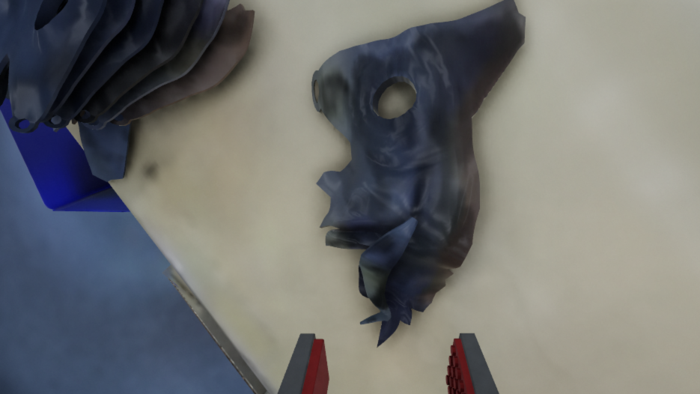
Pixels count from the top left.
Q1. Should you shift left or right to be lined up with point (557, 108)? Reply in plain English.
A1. My answer: right.

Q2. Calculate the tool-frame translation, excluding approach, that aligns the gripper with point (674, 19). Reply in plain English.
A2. It's 12.5 centimetres to the right and 10.1 centimetres up.

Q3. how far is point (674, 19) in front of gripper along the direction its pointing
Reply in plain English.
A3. About 9.2 centimetres along the axis.

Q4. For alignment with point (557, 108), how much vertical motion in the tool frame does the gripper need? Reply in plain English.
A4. 6.4 centimetres up in the tool frame.

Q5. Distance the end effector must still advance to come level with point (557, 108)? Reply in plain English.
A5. 9.1 centimetres or so.

